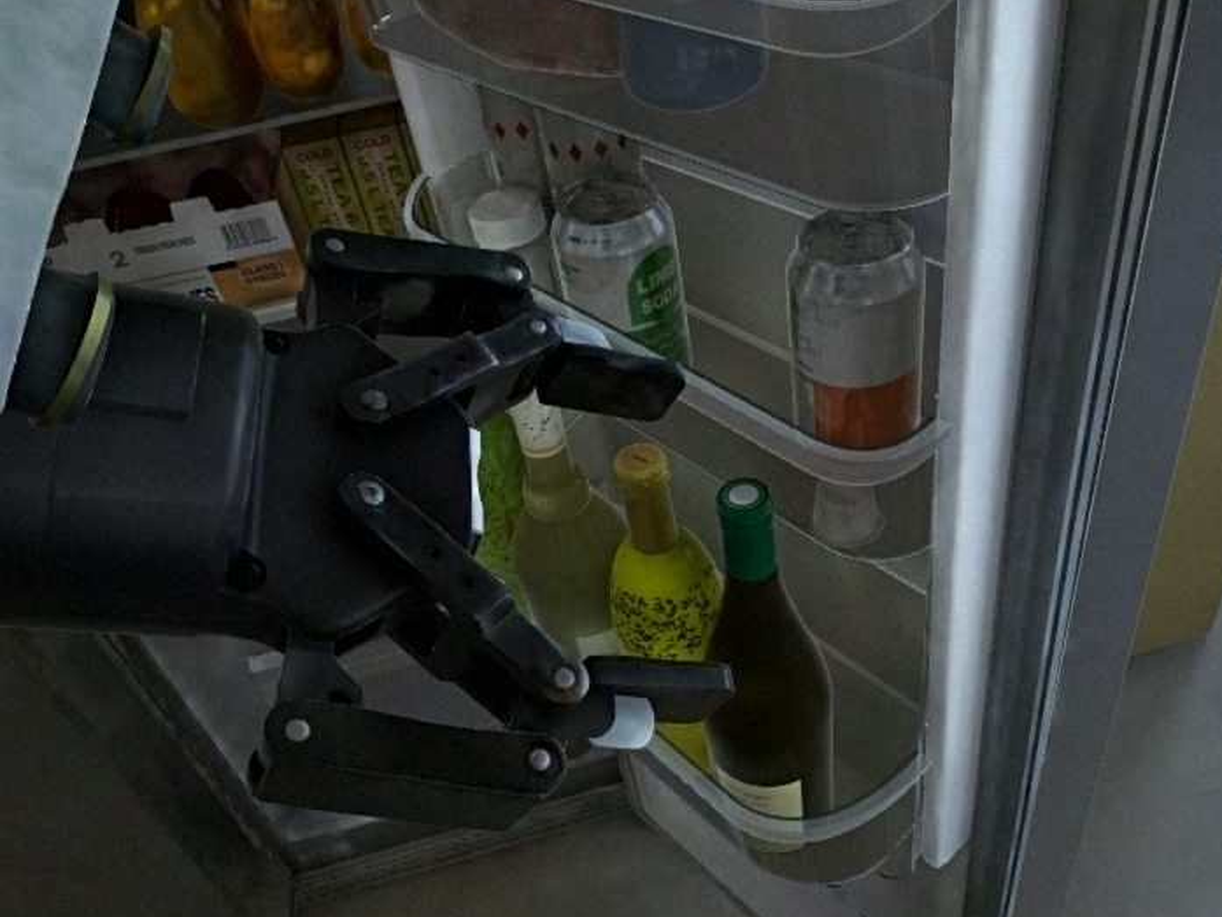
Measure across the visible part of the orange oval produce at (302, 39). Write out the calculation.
True size ≈ 6.7 cm
Opposite edges: (256, 44), (341, 35)
Size in pixels = √((341 - 256)² + (44 - 35)²) = 85 px
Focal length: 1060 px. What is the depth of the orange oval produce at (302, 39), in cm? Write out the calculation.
Depth = focal length · true size / size in pixels = 1060 · 6.7 / 85 = 83.6 cm
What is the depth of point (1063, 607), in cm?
53.5
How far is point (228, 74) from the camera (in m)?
0.837
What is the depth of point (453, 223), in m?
0.707
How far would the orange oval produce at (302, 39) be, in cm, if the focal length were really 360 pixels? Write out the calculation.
Depth = focal length · true size / size in pixels = 360 · 6.7 / 85 = 28.4 cm
